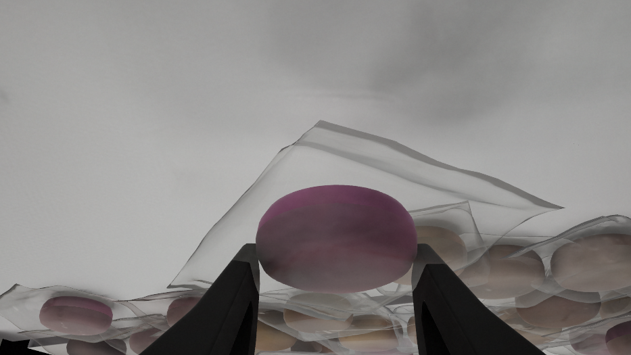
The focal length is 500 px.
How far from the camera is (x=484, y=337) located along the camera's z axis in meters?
0.089

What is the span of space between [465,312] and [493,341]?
0.033ft

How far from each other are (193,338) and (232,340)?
0.050 feet

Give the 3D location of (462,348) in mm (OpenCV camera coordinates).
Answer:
(27, 32, 92)

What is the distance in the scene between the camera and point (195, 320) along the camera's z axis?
0.312 feet

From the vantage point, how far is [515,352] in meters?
0.085

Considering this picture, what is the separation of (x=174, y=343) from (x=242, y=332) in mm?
36

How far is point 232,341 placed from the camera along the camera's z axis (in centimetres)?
10.3

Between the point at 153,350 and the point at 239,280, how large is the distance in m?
0.027

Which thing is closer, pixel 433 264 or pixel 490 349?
pixel 490 349

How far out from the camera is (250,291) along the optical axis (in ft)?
0.397

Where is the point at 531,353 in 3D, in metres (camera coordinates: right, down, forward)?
(0.036, 0.030, 0.084)

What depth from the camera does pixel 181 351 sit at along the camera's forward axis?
0.086 metres

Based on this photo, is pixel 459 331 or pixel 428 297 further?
pixel 428 297

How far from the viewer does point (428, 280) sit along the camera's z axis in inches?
4.55

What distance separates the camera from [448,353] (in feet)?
0.390

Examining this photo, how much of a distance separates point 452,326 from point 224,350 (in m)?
0.044

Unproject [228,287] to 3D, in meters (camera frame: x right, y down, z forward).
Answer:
(-0.018, 0.024, 0.108)

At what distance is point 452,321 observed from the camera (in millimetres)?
97

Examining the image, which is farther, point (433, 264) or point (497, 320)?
point (433, 264)
